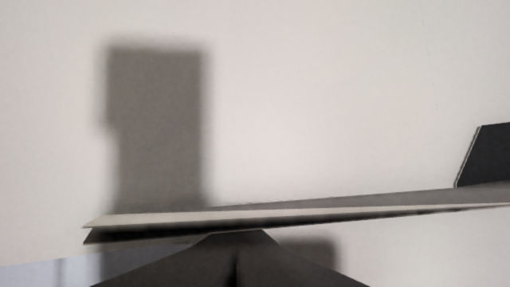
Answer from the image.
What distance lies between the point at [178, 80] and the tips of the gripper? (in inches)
2.3 in, roughly.
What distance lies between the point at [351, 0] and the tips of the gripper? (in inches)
3.5 in, roughly.
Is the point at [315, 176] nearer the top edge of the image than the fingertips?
Yes.
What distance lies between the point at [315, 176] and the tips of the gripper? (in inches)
1.9 in, roughly.
